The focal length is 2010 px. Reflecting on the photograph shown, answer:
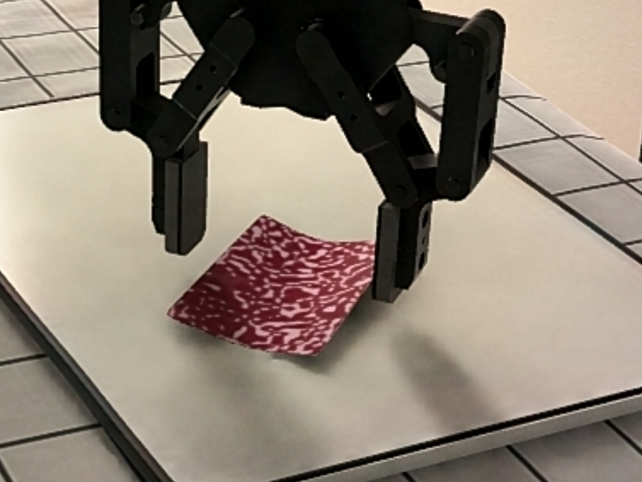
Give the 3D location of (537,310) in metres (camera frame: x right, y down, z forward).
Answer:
(0.076, 0.025, 0.714)

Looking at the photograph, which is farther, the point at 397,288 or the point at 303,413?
the point at 397,288

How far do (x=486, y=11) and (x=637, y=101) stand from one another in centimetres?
197.5

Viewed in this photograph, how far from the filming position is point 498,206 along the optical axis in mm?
788

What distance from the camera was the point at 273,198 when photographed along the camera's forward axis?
78.5cm

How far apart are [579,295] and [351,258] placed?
3.28 inches

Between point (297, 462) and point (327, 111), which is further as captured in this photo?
point (327, 111)

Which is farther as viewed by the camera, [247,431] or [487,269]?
[487,269]

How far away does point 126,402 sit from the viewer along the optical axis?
2.113ft

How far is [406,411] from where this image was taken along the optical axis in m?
0.65

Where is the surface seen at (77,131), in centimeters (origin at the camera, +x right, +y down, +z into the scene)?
(-10.1, -4.5, 83.1)

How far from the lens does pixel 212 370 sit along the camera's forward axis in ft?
2.18

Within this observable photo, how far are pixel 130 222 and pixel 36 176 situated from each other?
2.14 inches

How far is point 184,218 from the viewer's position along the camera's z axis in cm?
71.1

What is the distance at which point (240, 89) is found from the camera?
0.68 meters

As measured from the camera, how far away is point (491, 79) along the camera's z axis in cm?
66.0

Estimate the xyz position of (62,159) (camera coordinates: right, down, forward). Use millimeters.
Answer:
(-104, -33, 807)

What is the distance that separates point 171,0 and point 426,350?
0.482 feet

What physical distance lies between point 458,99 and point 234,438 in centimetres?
13.0

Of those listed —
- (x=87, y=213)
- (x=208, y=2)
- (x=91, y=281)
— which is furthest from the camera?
(x=87, y=213)

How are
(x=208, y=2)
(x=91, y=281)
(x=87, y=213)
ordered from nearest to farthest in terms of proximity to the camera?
1. (x=208, y=2)
2. (x=91, y=281)
3. (x=87, y=213)

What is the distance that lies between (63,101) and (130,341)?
0.21m

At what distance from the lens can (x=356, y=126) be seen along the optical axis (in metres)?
0.66
